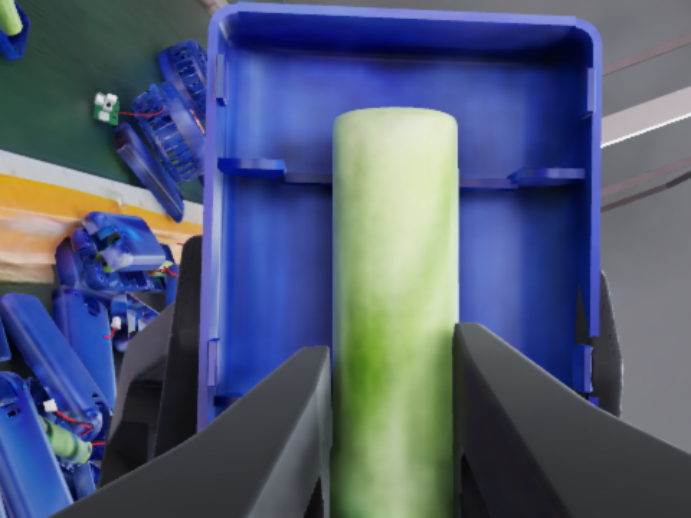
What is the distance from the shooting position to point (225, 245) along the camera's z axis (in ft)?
0.351

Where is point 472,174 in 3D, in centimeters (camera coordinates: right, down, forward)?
(1.5, -1.0, 11.2)

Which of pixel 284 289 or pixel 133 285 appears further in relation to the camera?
pixel 133 285

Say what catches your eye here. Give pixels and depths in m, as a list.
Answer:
- blue casing [17, 320]: 0.507 m

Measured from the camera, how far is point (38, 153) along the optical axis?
2.048 feet

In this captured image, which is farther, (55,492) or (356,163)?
(55,492)

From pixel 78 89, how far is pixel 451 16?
687mm

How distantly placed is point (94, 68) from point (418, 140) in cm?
75.2

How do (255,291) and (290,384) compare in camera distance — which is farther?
(255,291)

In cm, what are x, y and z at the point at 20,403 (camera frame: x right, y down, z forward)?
(-15.2, 6.8, 44.7)

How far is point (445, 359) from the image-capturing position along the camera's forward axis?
0.098 m

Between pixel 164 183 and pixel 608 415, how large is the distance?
0.758 m

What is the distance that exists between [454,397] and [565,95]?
3.9 centimetres

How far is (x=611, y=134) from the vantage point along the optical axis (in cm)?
126.9

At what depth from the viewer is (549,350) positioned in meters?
0.109

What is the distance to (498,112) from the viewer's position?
11.2cm

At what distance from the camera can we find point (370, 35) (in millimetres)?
107

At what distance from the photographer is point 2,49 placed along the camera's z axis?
2.019 feet
